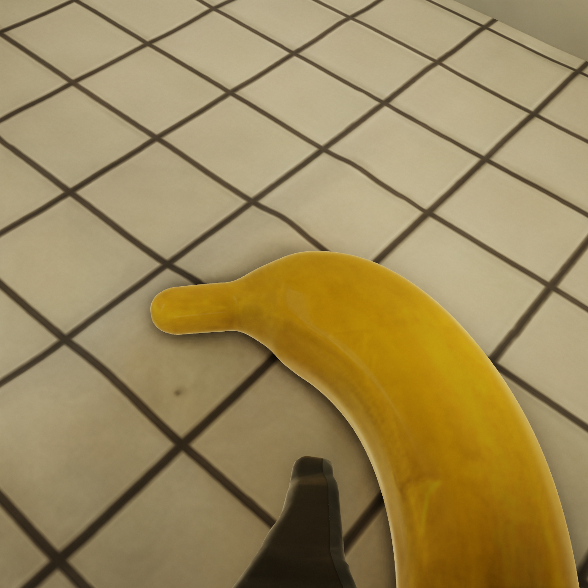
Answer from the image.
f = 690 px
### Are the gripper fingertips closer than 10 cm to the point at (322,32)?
no

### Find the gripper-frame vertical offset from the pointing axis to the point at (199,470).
down 2.1 cm

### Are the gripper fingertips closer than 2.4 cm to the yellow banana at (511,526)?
yes

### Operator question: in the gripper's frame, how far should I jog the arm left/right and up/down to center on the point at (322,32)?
left 1.7 cm, then up 10.1 cm

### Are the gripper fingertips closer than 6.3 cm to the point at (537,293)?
no

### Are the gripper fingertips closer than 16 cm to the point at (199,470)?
yes

